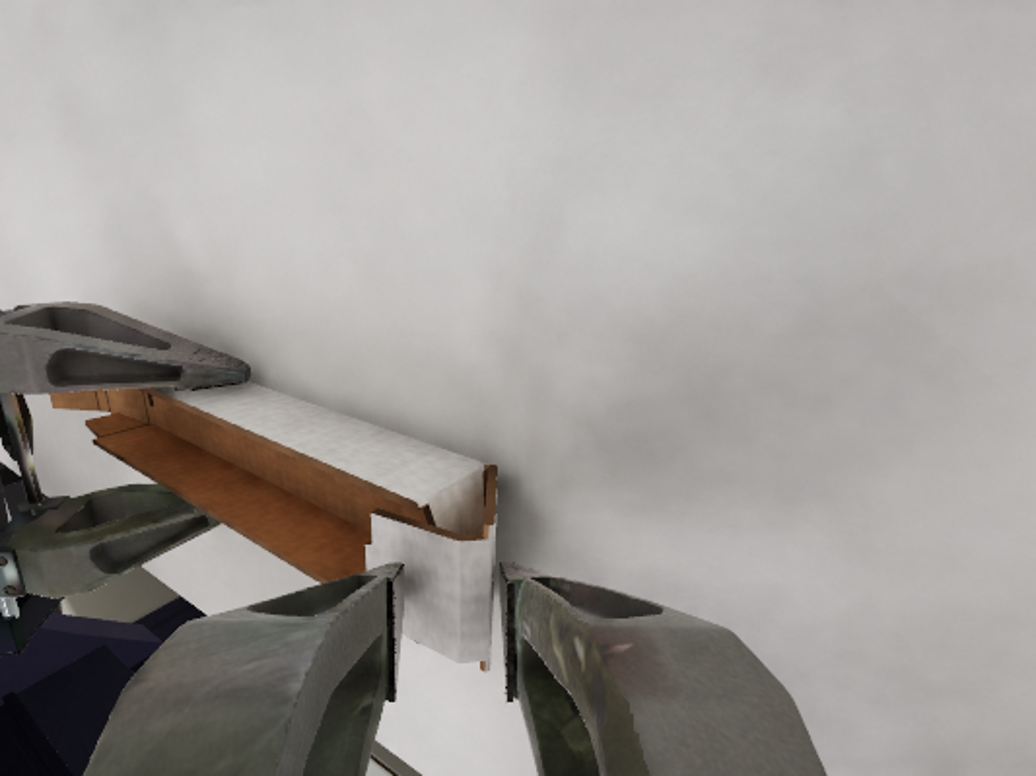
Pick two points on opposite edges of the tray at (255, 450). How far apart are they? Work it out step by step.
True size ≈ 4.9 cm
Edge pixels: (260, 546), (341, 414)
Size in the image = √((341 − 260)² + (546 − 414)²) = 155 px
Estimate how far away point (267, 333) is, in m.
0.199
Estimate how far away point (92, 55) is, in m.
0.222
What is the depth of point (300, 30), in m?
0.153
